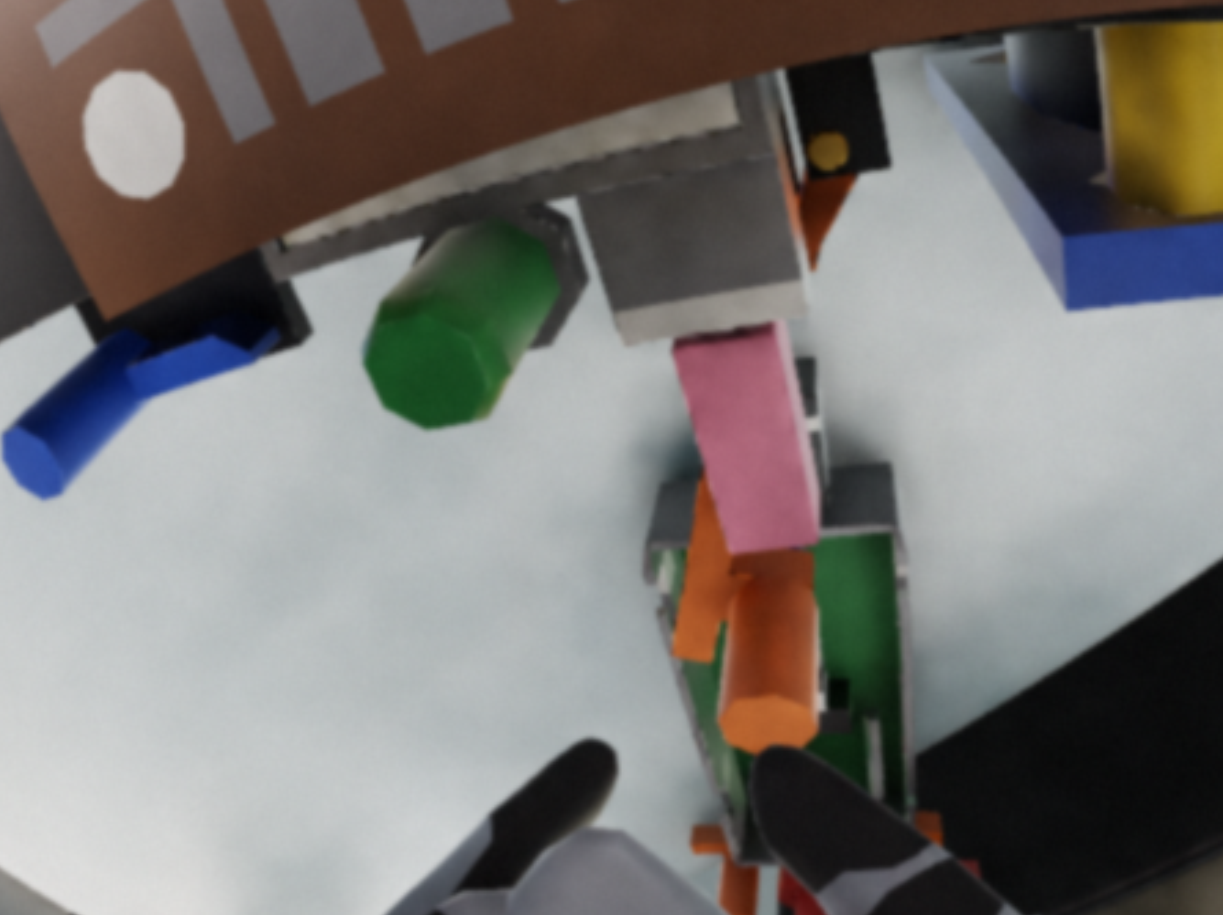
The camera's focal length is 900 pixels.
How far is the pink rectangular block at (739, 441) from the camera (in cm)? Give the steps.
True size ≈ 1.6 cm
Edge pixels: (699, 450), (807, 427)
Size in pixels = √((807 − 699)² + (450 − 427)²) = 110 px
Distance = focal length × true size / size in pixels = 900 × 1.6 / 110 = 13.1 cm
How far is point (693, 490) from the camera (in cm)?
24.4
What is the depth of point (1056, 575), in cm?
26.3
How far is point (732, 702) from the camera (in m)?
0.137
